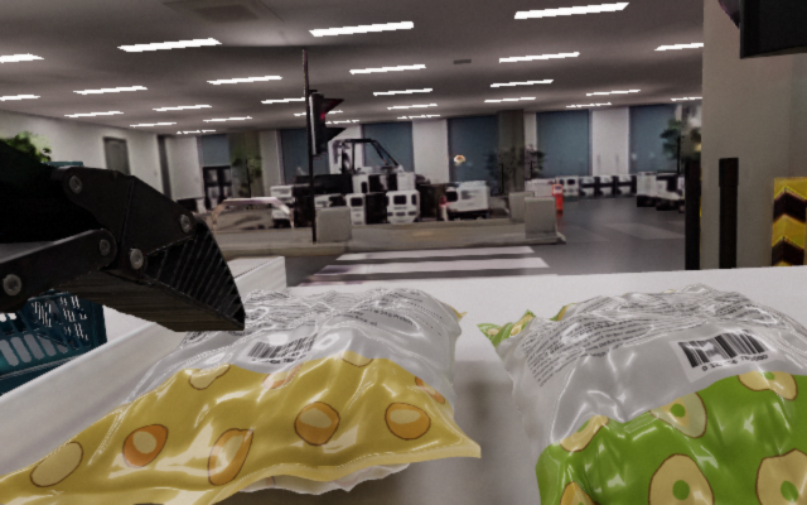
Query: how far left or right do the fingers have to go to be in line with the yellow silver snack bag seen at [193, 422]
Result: Left: 0.025 m
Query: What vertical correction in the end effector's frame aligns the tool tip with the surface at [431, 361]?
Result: Up: 0.030 m
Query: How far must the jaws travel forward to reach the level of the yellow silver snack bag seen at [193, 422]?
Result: 0.035 m
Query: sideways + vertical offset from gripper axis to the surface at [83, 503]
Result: Left: 0.055 m / down: 0.027 m
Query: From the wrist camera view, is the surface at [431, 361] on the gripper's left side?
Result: No
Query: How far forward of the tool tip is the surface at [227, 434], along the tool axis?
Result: 0.030 m
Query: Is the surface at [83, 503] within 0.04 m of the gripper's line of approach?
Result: No
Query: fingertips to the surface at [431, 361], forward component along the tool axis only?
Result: 0.082 m
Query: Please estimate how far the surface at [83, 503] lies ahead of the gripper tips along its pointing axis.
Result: 0.015 m
